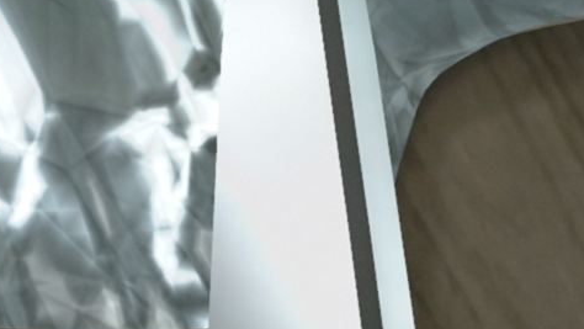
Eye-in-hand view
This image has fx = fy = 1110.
Report the point-to-point distance between the scissors at (302, 105) and the spot at pixel (174, 227). No need to be exact.
About 17 cm.
Tell me the distance from the viewpoint to the spot at pixel (253, 181). No need to be exact.
About 8 cm.
Which sits closer to the camera, the spot at pixel (518, 22) or the scissors at (302, 105), in this frame?
The scissors at (302, 105).
Tell me how far into the scene the spot at pixel (382, 116) sits, measured from the camera. No need to be exact.
About 8 cm.
Depth of the spot at pixel (137, 17) from the viewer? No need to be exact.
About 25 cm.
How far is the spot at pixel (477, 259) from me, looking through this camera? No need to be exact.
About 26 cm.
Could you estimate how far the spot at pixel (568, 303) is from the camera? No need to be exact.
About 26 cm.
Distance of the spot at pixel (174, 227) from the lens? No need to be exact.
About 25 cm.
